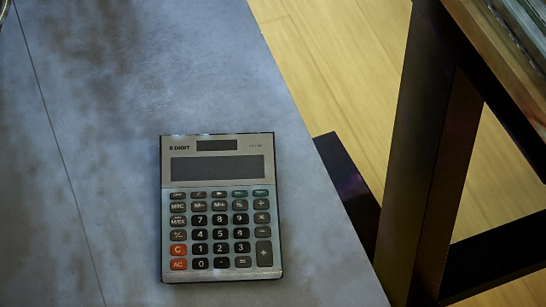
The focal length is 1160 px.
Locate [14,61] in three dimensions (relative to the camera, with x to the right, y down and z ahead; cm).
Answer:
(-24.6, -8.7, 110.7)

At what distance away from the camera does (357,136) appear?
2.028 metres

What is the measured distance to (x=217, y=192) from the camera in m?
0.997

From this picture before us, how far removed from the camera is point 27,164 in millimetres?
1033

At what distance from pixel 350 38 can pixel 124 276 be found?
4.178 feet

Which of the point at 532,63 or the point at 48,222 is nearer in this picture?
the point at 48,222

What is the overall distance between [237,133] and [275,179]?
55 mm

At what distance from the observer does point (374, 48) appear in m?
2.156

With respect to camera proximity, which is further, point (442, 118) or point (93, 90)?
point (442, 118)

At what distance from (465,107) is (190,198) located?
0.426m

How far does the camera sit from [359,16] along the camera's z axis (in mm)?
2205

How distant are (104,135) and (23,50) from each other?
0.439 ft

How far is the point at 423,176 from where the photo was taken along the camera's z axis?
1.411 metres

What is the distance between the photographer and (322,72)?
211.7 cm

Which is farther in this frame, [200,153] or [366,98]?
[366,98]

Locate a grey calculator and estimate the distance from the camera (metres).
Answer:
[242, 212], 0.988 metres

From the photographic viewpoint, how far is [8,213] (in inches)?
39.40

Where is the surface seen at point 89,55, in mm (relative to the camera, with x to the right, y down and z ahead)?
(-176, -94, 1114)
